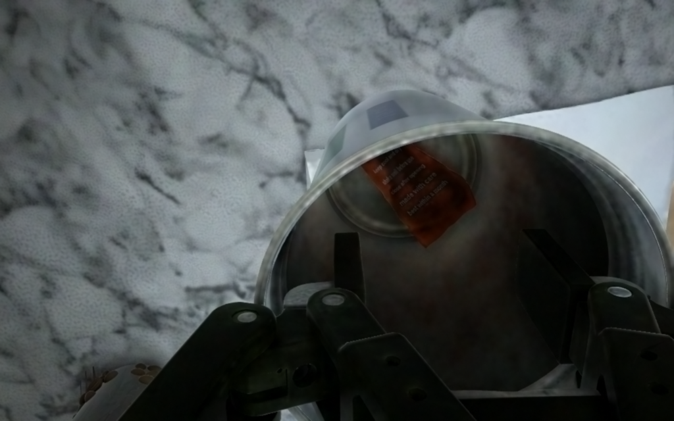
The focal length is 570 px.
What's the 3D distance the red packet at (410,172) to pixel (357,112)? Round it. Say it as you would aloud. four centimetres
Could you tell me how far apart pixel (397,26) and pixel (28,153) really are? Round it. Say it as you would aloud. twenty-three centimetres
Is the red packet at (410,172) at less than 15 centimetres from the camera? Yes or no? no
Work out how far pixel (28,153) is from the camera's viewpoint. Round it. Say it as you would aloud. thirty-four centimetres
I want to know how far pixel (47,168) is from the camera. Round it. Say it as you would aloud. thirty-five centimetres
